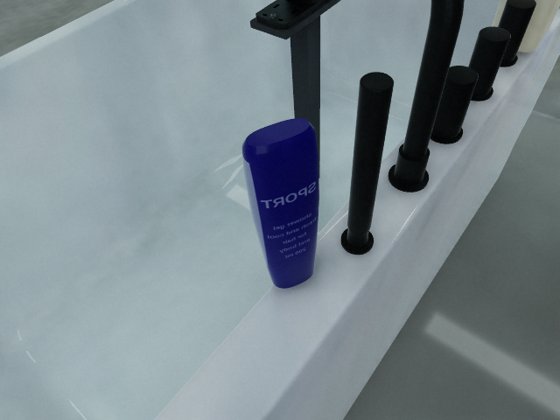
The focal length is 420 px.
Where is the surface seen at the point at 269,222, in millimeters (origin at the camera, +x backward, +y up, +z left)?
(-320, -10, 8)

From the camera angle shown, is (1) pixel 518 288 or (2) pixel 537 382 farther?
(1) pixel 518 288

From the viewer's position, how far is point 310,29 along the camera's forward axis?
770 mm

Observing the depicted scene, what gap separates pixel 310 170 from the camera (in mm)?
296

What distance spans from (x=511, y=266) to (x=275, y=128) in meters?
0.984

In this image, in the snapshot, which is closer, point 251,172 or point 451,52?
point 251,172

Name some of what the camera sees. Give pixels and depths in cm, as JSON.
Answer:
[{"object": "black tap knob", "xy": [480, 61], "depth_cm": 53.1}, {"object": "blue bottle", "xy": [276, 199], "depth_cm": 30.1}, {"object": "black hand shower", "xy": [375, 117], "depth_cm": 29.7}, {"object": "black gooseneck tub spout", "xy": [428, 101], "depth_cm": 39.0}]

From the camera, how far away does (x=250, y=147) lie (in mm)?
269

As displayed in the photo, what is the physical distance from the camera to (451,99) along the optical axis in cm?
47.5

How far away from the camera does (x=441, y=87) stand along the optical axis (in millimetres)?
380

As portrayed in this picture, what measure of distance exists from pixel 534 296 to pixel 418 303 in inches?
10.74

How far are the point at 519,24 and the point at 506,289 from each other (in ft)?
2.176

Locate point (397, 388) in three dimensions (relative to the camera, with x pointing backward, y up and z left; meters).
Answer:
(-0.881, -0.380, -0.250)

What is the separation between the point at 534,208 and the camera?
1.151 meters

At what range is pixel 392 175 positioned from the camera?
1.595 ft

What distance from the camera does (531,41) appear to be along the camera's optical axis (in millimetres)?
612

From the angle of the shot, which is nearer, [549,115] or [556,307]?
[556,307]

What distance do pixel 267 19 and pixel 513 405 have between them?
0.886 meters
